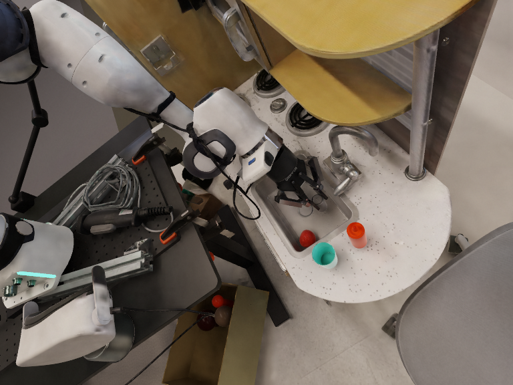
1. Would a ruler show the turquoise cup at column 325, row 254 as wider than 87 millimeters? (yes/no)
no
